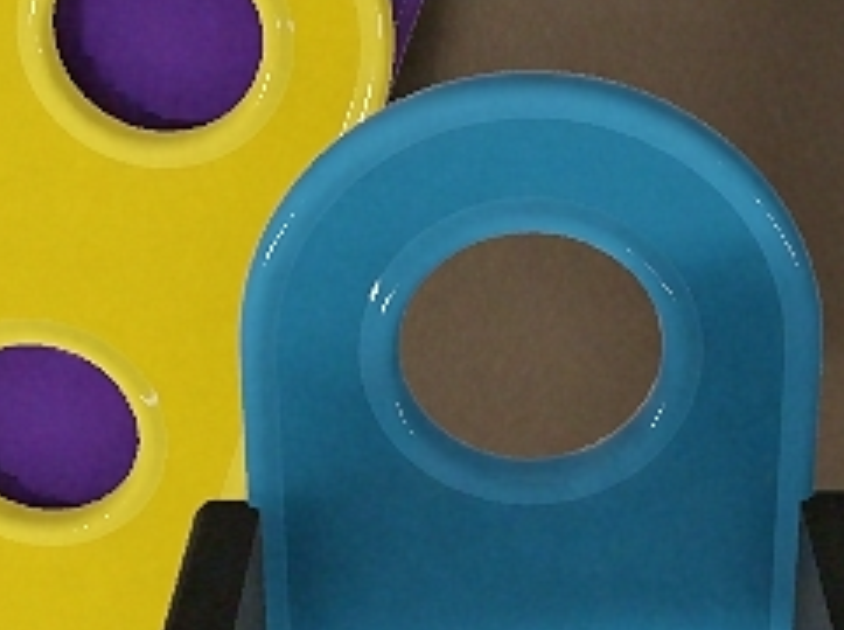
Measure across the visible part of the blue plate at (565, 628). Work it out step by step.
Physical size ≈ 5.1 cm
Edge pixels: (246, 458), (815, 458)
Apparent size = 815 - 246 = 569 px
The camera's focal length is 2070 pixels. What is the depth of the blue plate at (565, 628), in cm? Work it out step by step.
Depth = focal length · physical size / apparent size = 2070 · 5.1 / 569 = 18.6 cm
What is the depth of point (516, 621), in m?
0.19
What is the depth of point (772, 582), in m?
0.19
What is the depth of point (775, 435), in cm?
18.6
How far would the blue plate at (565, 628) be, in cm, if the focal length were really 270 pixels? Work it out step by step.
Depth = focal length · physical size / apparent size = 270 · 5.1 / 569 = 2.4 cm
